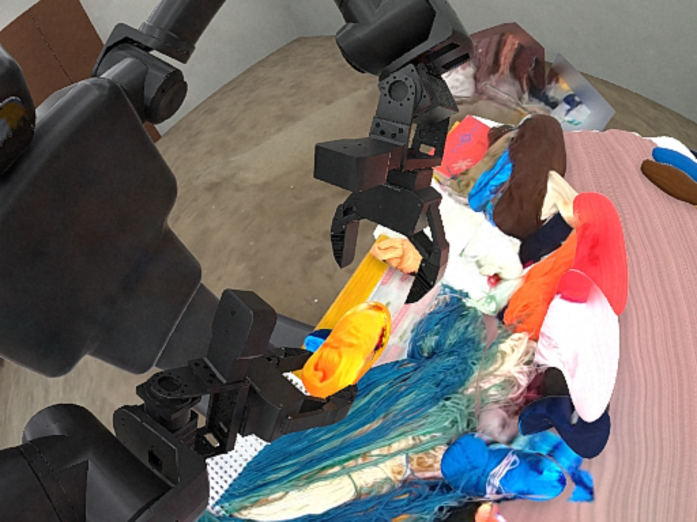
1. camera to the coral-red yarn skein at (601, 238) distance pls
[inches] Digits only.
15.0
2. how far is the white yarn at (493, 287) from the blue threads at (426, 379) in real life
[inches] Digits only.
9.9
3. Is the white yarn at (493, 287) nearer to the point the photo was taken from than the golden yarn skein at (364, 348)?
nope
4. How far is the blue threads at (426, 379) from me, looking through this camera in inches? Digits only.
19.2
5. Tell me the distance between the camera and the cream threads at (402, 466). [inches] Digits only.
16.5
6. I'm checking: the pale pink yarn at (587, 371) further than 5 inches from the camera?
yep
7. Distance of the point at (23, 335) from the lens in inches? Digits only.
8.1
8. how far apart the golden yarn skein at (364, 348) and the point at (192, 507)
[inches] Digits only.
11.2
